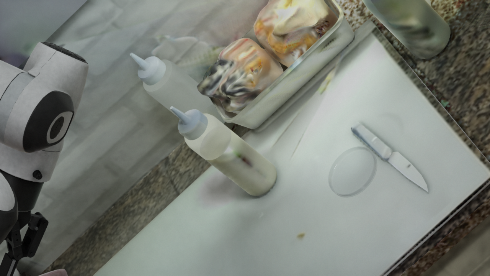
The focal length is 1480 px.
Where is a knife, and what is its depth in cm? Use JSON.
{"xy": [394, 160], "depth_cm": 205.9}
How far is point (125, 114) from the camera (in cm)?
231.0
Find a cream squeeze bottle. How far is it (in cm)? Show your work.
Pixel: (224, 157)
Edge pixels: (220, 171), (244, 141)
Size in pixels = √((244 - 220)² + (171 - 141)²) = 38 px
Real size ≈ 5.6 cm
Depth = focal length × real size / size in pixels = 1480 × 5.6 / 38 = 218.1 cm
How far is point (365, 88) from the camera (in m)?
2.17
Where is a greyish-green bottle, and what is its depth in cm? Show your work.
Pixel: (413, 17)
Edge pixels: (393, 34), (426, 1)
Size in pixels = √((426 - 393)² + (34 - 1)²) = 47 px
Real size ≈ 6.6 cm
Depth = focal length × real size / size in pixels = 1480 × 6.6 / 47 = 207.8 cm
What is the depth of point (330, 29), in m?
2.18
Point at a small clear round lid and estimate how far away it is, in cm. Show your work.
Pixel: (342, 174)
Edge pixels: (333, 191), (372, 152)
Size in pixels = √((372 - 333)² + (191 - 152)²) = 55 px
Real size ≈ 7.8 cm
Depth = focal length × real size / size in pixels = 1480 × 7.8 / 55 = 209.9 cm
